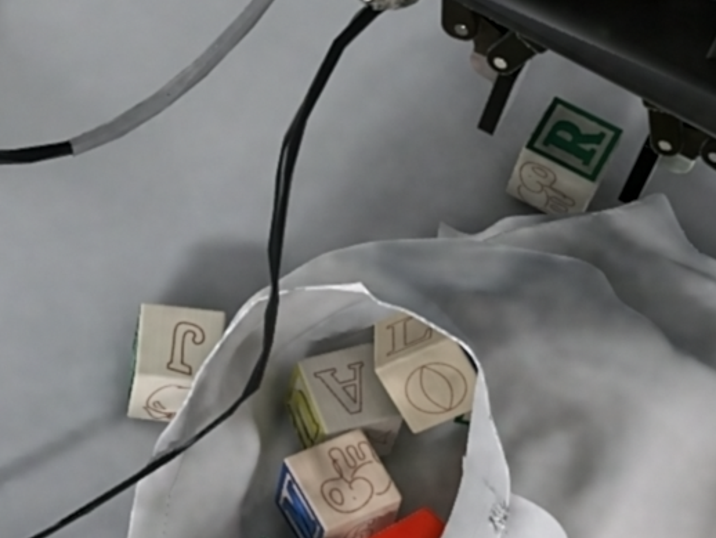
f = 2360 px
Is pixel (658, 244) more distant from the camera than 63 cm? Yes or no?
Yes.
is the alphabet block near (575, 161) closer than 50 cm to the camera
Yes or no?
No.
Quick one: how much further out is pixel (173, 203) than pixel (372, 278)?
About 16.6 cm.
Pick the nearer of pixel (389, 280) and pixel (194, 158).
That would be pixel (389, 280).
